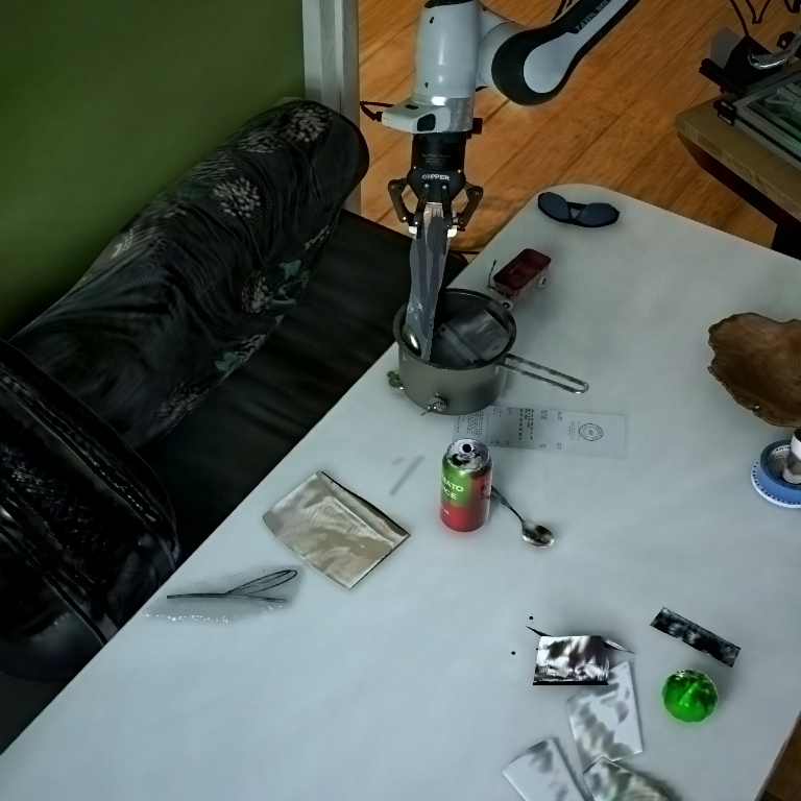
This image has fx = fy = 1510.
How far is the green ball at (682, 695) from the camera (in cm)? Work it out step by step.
True span ~ 6.5 cm
Opposite edges: (661, 695), (717, 695)
Span in pixels = 717 - 661 = 56 px
Depth = focal length * true span / span in pixels = 1510 * 6.5 / 56 = 175.3 cm
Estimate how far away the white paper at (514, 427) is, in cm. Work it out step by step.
True span ~ 24.1 cm
Opposite edges: (453, 422), (624, 436)
Span in pixels = sqrt((624 - 453)**2 + (436 - 422)**2) = 172 px
Depth = focal length * true span / span in pixels = 1510 * 24.1 / 172 = 211.6 cm
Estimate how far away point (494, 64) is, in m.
2.020
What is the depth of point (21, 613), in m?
1.928
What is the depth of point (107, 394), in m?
2.299
